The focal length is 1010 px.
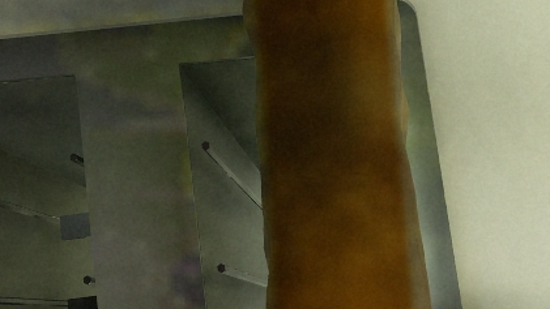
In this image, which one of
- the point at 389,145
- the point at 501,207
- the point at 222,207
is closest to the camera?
the point at 389,145

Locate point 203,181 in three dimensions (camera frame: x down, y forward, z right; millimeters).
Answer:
(4, 149, -11)

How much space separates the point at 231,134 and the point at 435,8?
2.70 inches

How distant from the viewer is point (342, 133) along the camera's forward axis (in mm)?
105

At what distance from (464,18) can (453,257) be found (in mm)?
32

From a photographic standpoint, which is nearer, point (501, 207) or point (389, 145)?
point (389, 145)

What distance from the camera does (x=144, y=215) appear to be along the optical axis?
0.137m

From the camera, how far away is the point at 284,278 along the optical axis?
102 millimetres

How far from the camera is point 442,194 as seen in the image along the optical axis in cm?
13.5

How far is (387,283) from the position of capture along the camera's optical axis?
0.330 ft

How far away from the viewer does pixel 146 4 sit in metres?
0.139

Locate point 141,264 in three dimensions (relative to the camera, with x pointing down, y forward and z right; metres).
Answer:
(0.015, 0.136, -0.018)

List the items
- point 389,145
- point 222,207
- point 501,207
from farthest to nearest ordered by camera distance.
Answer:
1. point 222,207
2. point 501,207
3. point 389,145

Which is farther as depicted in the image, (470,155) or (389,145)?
(470,155)

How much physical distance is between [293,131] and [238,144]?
102mm

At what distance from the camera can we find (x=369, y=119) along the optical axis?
10.5cm

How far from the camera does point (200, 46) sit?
14.1 centimetres

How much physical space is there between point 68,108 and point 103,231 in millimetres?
32

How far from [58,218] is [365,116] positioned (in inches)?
4.88

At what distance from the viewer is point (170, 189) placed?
138 millimetres

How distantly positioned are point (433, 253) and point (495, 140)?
1.7 centimetres

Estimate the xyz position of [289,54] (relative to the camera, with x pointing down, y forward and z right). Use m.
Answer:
(-0.011, 0.107, 0.002)
